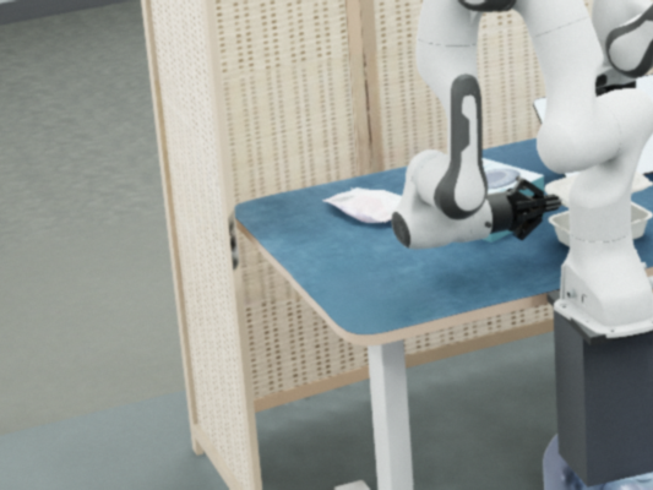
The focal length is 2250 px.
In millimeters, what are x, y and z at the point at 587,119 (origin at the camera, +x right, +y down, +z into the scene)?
(452, -218, 3893)

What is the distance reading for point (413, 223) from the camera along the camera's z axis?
410.3cm

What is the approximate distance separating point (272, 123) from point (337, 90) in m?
0.171

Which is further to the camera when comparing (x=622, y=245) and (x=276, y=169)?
(x=276, y=169)

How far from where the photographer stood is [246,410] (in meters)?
4.640

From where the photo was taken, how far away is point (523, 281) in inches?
166.42

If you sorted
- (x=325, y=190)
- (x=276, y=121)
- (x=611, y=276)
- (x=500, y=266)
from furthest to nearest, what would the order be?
1. (x=276, y=121)
2. (x=325, y=190)
3. (x=500, y=266)
4. (x=611, y=276)

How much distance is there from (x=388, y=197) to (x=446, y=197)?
0.519m

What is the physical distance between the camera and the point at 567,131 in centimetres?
387.7

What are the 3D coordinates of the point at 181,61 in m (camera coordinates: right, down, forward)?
(-0.295, -0.374, 4.595)

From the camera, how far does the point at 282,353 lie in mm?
5235

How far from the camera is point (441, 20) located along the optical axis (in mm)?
4002

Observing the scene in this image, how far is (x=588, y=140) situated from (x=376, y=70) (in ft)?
4.140

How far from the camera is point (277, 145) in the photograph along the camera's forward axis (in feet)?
16.534

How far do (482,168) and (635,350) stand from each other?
1.434 feet

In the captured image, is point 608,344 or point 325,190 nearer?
point 608,344

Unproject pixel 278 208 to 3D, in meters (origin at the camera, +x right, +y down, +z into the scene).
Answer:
(-0.098, -0.074, 4.632)

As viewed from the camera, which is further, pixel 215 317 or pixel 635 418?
pixel 215 317

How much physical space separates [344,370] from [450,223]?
1.263 metres

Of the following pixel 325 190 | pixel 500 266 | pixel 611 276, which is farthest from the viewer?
pixel 325 190

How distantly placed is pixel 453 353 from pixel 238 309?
102.4 cm

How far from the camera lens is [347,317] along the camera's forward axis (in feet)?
13.581

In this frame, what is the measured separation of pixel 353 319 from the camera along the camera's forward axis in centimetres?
413.3
